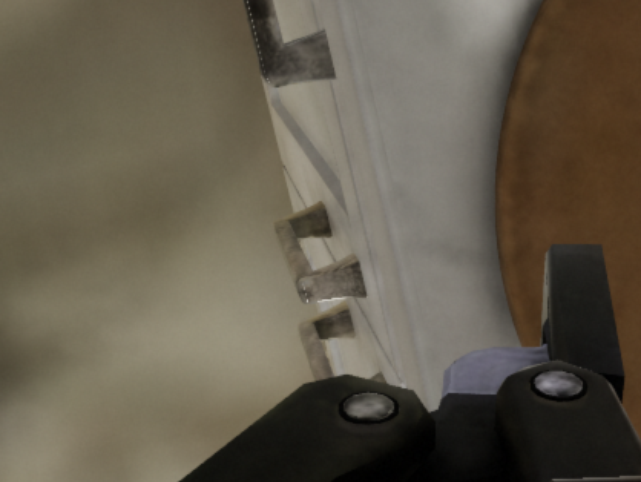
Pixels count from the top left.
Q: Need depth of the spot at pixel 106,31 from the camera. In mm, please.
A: 1173
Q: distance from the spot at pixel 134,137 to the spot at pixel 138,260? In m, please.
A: 0.119
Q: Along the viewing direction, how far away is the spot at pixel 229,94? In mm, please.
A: 1199
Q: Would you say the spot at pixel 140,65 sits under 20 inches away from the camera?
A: nope
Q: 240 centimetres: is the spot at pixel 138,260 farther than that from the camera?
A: nope
